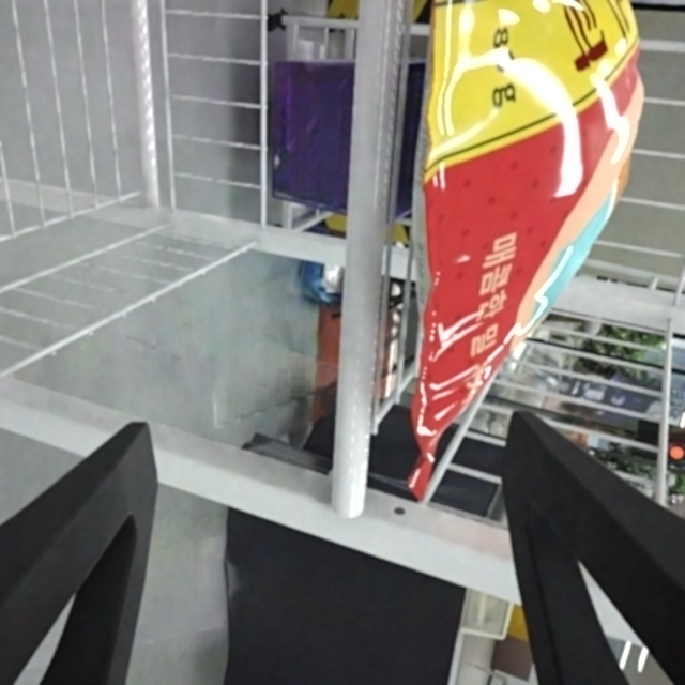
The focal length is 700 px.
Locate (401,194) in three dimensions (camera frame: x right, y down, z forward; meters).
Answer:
(0.159, -0.396, 1.879)

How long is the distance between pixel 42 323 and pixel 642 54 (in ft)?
4.92

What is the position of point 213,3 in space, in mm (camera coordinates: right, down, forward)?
(-273, -718, 1490)

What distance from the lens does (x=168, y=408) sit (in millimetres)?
1671

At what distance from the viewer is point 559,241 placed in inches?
7.28

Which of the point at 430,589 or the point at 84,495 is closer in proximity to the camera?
the point at 84,495

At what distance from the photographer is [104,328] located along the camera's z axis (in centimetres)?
139.7

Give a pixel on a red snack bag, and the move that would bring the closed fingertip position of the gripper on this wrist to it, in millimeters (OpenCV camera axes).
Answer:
(526,207), offset (46, -49, 50)

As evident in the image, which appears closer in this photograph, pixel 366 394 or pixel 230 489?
pixel 366 394

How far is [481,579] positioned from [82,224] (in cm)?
122.0

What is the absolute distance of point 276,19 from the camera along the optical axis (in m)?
1.65

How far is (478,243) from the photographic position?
0.538ft

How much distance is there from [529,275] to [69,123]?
119.1cm

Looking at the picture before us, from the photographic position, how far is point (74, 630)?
9.7cm

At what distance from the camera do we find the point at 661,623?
0.07 meters

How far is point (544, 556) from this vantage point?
0.334 feet

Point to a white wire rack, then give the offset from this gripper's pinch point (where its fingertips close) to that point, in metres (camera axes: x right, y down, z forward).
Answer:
[263,483], offset (-0.024, 0.030, 0.118)

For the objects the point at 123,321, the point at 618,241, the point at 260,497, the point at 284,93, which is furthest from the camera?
the point at 618,241

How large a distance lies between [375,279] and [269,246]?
311 mm
